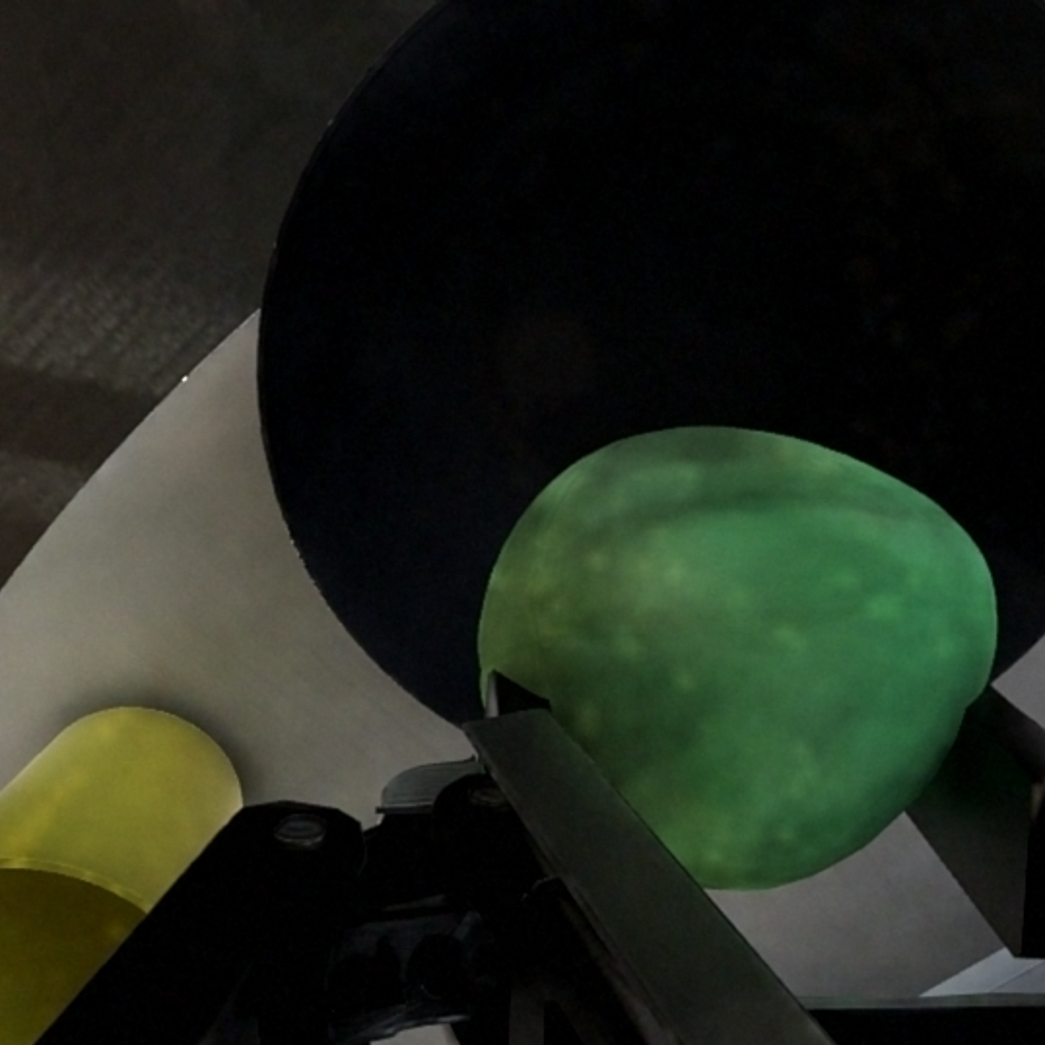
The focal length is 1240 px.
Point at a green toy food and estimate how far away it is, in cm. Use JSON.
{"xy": [777, 680], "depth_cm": 13.6}
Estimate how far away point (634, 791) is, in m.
0.145
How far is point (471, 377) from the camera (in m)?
0.292
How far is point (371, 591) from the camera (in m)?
0.262
